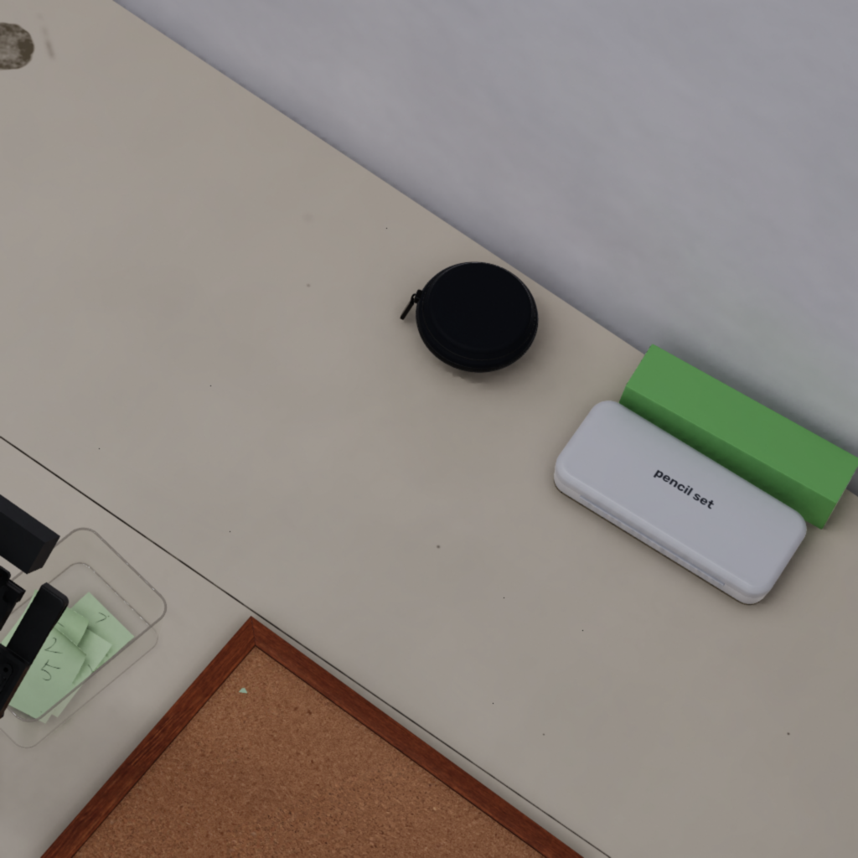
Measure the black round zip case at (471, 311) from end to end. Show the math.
Physical size: about 9.9 cm
Opposite edges: (437, 273), (516, 360)
Size in pixels = sqrt((516 - 437)^2 + (360 - 273)^2) = 118 px
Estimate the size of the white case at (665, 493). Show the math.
Physical size: about 20.3 cm
Opposite edges: (572, 436), (785, 567)
Size in pixels = sqrt((785 - 572)^2 + (567 - 436)^2) = 250 px
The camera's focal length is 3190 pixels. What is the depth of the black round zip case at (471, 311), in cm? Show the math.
Distance = focal length * physical size / size in pixels = 3190 * 9.9 / 118 = 267.6 cm
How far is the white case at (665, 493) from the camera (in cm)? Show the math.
Distance = focal length * physical size / size in pixels = 3190 * 20.3 / 250 = 259.0 cm
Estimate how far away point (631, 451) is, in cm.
260.4
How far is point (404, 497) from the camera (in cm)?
258.7
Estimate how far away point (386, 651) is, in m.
2.516
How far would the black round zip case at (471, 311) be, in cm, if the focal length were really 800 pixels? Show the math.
Distance = focal length * physical size / size in pixels = 800 * 9.9 / 118 = 67.1 cm
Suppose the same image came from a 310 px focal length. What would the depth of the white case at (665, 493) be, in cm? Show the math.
Distance = focal length * physical size / size in pixels = 310 * 20.3 / 250 = 25.2 cm
